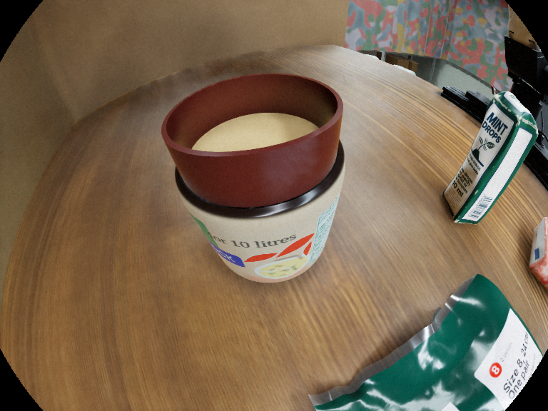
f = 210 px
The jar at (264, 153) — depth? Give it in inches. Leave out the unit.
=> 1.8
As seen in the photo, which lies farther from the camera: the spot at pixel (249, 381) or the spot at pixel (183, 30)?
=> spot at pixel (183, 30)
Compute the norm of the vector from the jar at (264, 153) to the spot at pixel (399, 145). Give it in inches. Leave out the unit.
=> 7.3
